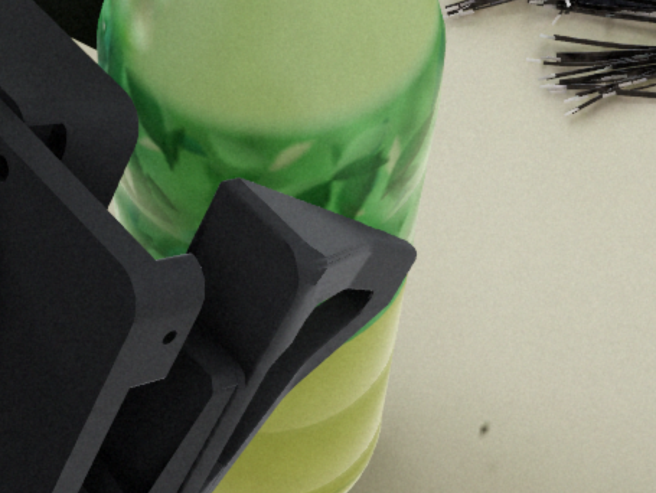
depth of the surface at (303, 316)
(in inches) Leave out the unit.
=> 8.5
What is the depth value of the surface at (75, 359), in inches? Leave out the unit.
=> 7.6
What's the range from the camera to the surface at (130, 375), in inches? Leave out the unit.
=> 7.6
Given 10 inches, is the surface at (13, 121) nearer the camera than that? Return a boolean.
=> true
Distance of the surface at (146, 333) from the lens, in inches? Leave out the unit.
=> 7.4
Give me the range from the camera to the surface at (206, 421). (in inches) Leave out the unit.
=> 8.4
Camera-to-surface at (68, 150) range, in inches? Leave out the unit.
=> 8.2
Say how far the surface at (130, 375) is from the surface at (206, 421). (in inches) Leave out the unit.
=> 0.9
